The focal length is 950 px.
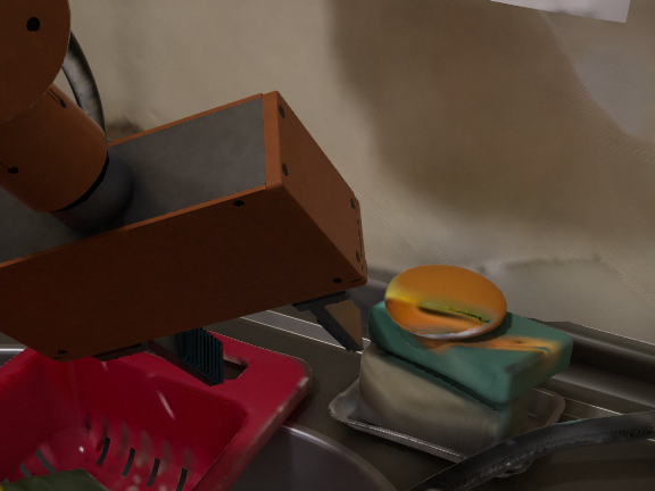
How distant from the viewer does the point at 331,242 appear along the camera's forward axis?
37.1 cm

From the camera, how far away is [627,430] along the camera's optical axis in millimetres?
576

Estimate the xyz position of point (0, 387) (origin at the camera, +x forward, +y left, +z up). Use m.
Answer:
(0.653, 0.223, -0.097)

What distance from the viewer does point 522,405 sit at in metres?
0.621

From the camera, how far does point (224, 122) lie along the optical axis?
0.358 m

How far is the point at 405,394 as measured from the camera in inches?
24.30

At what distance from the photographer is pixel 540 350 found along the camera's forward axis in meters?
0.581

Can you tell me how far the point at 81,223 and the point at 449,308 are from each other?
11.20 inches

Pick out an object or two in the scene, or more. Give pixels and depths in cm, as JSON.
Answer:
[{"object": "hose", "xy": [480, 468], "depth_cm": 57.0}, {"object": "grey sponge tray", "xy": [349, 396], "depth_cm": 65.9}, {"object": "orange scrubber", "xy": [479, 304], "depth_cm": 58.5}]

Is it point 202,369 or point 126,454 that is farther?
point 126,454

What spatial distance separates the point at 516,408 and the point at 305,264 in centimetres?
27.6

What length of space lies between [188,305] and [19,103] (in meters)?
0.188

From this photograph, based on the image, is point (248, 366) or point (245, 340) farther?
point (245, 340)

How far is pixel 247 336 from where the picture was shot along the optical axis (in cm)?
73.8

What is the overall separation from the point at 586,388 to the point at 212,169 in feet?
1.388

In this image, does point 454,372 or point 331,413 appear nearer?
point 454,372

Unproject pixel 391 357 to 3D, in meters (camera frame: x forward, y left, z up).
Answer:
(0.624, -0.042, -0.074)

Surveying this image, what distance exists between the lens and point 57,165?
0.326m
